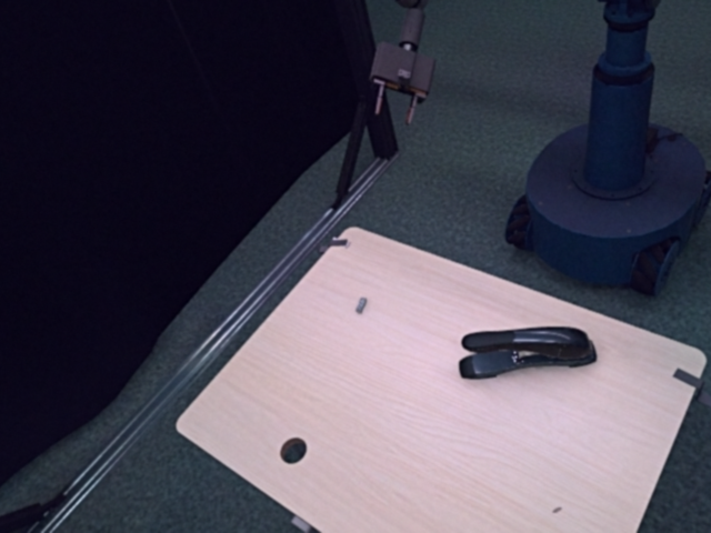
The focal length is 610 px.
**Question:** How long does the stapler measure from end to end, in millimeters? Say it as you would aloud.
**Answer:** two hundred twenty-seven millimetres

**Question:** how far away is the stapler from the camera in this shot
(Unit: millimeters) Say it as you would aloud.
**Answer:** one thousand seventy-five millimetres

